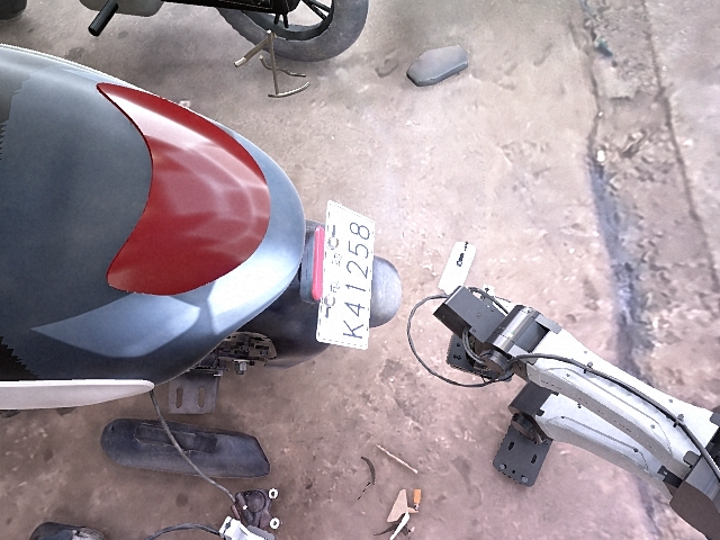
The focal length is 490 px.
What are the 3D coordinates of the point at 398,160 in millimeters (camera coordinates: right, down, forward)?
(88, -248, 1116)

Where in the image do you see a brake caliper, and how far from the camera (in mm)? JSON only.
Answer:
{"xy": [257, 498], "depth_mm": 800}

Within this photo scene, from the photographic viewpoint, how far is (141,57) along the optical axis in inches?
54.12

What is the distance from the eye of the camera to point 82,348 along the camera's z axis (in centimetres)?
37.4

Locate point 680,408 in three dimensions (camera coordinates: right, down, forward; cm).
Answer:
(31.8, 13.8, 48.9)

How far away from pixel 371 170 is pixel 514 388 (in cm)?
55.5

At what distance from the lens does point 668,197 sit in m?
1.021

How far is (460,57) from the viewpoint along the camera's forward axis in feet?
3.947

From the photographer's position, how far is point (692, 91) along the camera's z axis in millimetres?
1119

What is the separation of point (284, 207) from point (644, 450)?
0.494 meters

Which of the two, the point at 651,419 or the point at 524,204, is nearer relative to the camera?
the point at 651,419

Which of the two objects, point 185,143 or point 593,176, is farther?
point 593,176

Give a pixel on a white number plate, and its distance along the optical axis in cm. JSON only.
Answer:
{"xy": [350, 312], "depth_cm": 62.9}

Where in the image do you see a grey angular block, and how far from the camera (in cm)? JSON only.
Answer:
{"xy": [429, 71], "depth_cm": 119.6}

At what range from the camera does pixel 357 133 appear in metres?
1.164

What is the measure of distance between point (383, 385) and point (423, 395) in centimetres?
7.6

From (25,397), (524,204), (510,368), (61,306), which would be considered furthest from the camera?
(524,204)

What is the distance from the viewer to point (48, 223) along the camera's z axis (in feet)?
1.132

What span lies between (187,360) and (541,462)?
0.631m

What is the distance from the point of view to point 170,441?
0.804 meters
